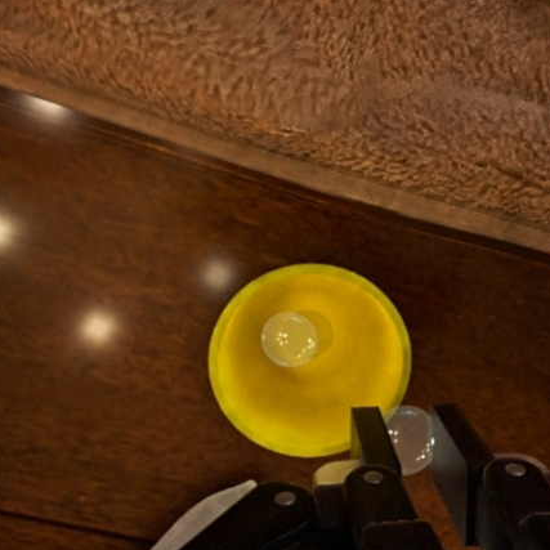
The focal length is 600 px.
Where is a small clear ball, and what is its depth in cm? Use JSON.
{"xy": [300, 343], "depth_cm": 19.9}
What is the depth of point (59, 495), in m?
0.222
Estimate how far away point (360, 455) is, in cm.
14.5
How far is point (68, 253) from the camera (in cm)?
19.9
